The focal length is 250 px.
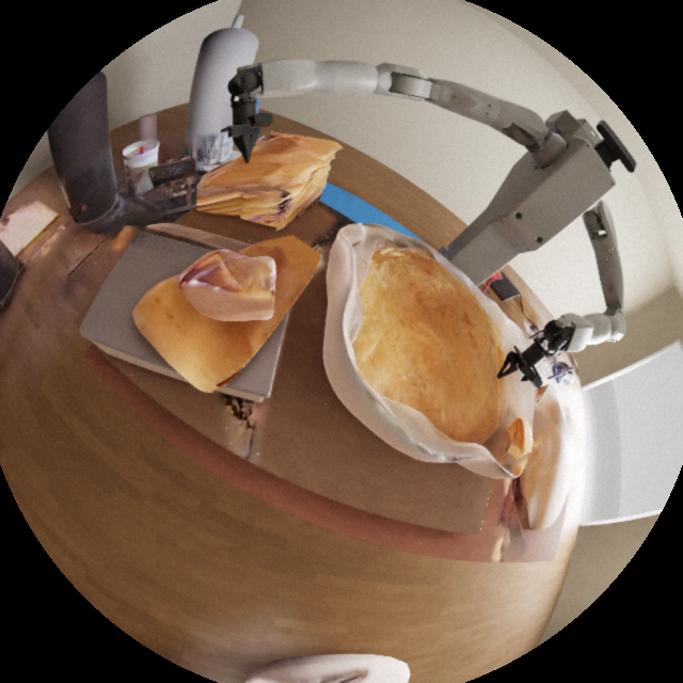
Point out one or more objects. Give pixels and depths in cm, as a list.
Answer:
- small wrapped food (229,282): 32.6 cm
- folded flatbread (278,175): 51.6 cm

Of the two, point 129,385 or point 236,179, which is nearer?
point 129,385

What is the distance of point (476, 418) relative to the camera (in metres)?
0.56

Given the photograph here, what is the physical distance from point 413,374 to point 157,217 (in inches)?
74.62

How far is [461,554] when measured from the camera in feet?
1.50

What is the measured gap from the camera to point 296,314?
20.41 inches

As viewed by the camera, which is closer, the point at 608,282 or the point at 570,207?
the point at 570,207

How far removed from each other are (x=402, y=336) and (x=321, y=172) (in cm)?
52.9

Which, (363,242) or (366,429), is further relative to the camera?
(363,242)

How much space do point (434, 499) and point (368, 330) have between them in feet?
1.38

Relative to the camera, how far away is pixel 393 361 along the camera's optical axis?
520mm

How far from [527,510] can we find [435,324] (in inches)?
29.34

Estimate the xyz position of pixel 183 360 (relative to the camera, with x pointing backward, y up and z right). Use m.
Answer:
(-0.282, -0.024, -0.208)

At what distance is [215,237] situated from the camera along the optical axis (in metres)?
0.46

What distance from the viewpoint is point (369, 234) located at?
0.62 metres

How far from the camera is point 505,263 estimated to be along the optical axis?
81.1 cm

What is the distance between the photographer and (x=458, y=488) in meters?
0.50

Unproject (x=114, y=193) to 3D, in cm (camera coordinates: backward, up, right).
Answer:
(-108.8, 111.8, -171.5)
